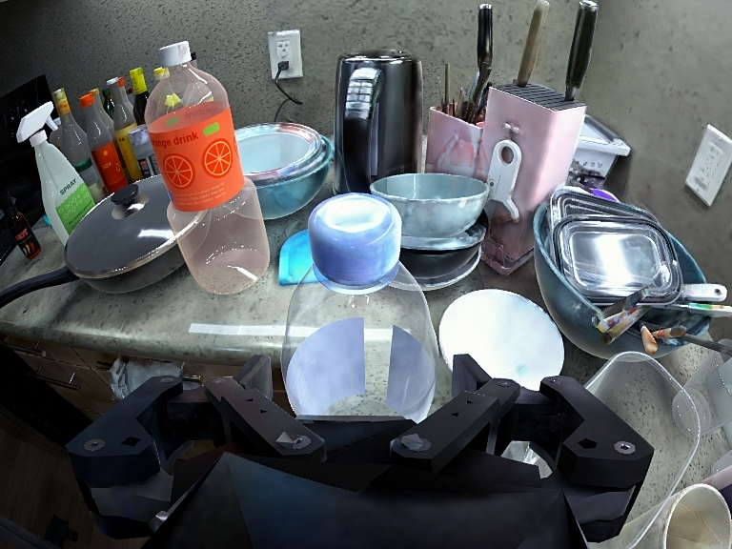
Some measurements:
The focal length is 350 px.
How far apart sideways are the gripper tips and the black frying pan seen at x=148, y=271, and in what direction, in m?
0.295 m left
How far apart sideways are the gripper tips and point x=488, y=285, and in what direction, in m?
0.163 m right
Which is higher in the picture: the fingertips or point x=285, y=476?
the fingertips
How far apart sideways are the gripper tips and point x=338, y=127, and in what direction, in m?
0.039 m left
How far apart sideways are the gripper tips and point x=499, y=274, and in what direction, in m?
0.186 m right
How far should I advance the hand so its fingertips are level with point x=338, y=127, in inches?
approx. 13.6 in
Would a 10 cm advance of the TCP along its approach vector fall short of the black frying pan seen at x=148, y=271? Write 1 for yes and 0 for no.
1
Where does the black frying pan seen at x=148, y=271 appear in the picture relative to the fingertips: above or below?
above
